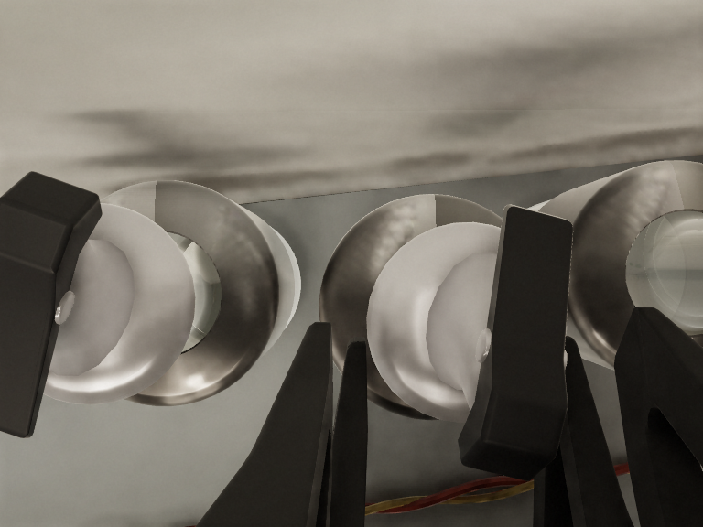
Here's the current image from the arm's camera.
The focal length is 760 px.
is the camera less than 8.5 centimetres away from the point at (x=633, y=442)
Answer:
no
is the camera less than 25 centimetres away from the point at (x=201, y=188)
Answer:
yes
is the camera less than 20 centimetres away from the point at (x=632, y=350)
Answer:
yes
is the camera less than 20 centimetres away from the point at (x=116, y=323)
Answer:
yes
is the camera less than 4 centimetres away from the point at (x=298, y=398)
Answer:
no
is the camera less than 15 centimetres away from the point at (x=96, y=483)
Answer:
no
